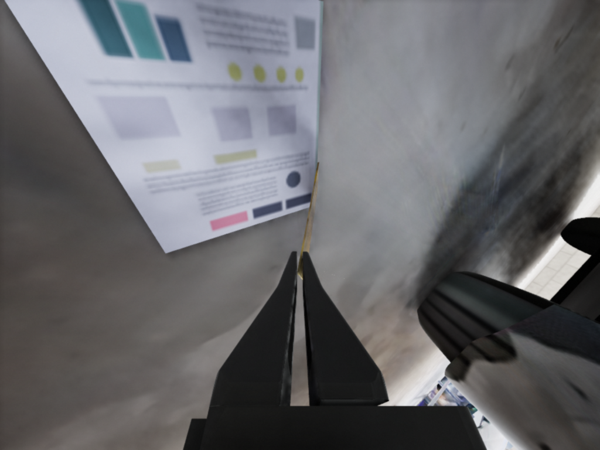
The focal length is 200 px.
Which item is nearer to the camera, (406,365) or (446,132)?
(446,132)

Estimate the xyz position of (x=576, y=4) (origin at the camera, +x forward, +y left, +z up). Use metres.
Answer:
(0.274, -0.373, 0.298)

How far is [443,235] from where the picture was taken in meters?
0.421

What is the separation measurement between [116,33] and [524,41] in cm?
42.3

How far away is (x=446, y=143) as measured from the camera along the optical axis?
0.271 meters

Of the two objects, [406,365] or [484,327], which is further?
[406,365]

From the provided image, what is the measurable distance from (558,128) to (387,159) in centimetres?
59.7

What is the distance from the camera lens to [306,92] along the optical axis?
14.4 centimetres

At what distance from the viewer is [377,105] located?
0.608 ft

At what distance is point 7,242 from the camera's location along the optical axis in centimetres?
10.6

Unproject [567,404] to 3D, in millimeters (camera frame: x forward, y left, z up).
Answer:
(231, -305, -205)

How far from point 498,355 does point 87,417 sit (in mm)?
488

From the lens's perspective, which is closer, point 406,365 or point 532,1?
point 532,1

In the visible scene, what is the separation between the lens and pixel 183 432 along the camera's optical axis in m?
0.272

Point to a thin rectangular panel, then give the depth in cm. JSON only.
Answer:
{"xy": [310, 212], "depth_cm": 13.9}

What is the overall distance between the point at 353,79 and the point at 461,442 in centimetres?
20.3

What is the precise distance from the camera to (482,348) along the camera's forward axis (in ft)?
1.011

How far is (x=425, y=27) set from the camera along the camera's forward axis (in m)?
0.173
